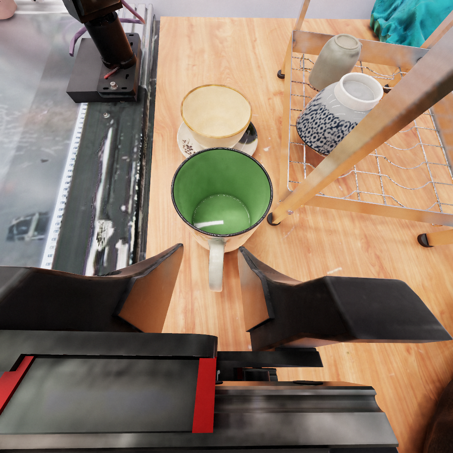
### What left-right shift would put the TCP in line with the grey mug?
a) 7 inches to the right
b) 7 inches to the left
a)

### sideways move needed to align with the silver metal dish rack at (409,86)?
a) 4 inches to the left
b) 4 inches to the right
b)

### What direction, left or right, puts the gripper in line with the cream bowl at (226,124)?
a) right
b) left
a)

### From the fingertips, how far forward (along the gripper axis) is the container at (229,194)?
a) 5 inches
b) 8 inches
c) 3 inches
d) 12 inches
a)

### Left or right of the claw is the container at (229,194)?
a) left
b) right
b)

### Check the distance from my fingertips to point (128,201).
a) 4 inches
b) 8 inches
b)

